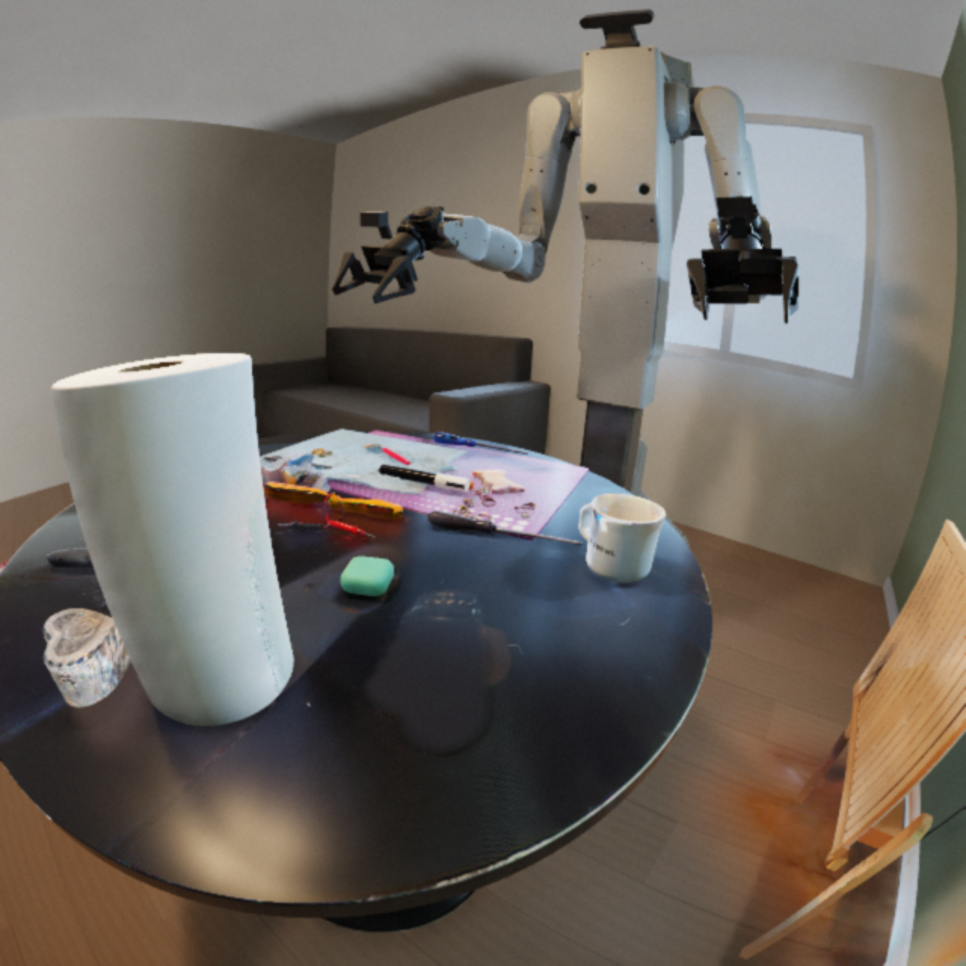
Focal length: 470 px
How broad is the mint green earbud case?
1.8 inches.
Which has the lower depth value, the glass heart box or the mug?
The glass heart box.
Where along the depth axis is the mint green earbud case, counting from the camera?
16.9 inches.
